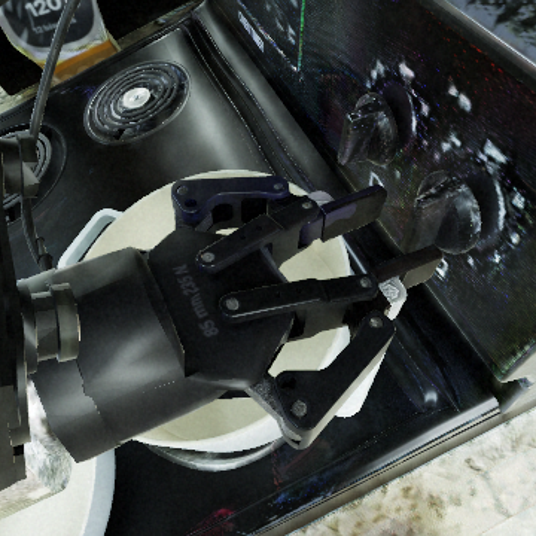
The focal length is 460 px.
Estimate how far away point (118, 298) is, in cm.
16.1
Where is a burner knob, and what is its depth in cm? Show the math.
Pixel: (454, 219)
Opposite edges: (411, 212), (479, 212)
Apparent size = 479 - 411 = 68 px
Real size ≈ 3.0 cm
Distance = focal length * real size / apparent size = 460 * 3.0 / 68 = 20.3 cm
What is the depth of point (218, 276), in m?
0.199
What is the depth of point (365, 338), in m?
0.180
